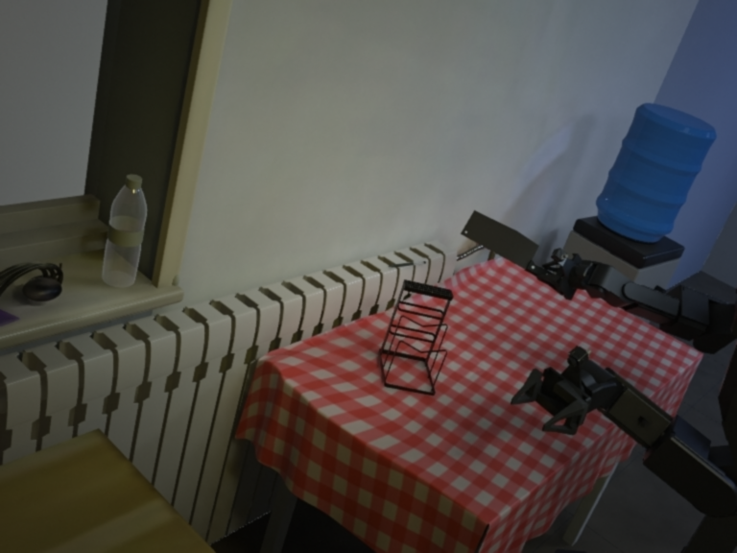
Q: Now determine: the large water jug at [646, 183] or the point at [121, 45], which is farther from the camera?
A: large water jug at [646, 183]
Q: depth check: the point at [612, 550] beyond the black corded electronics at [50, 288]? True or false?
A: true
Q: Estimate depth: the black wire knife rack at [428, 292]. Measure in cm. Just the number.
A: 184
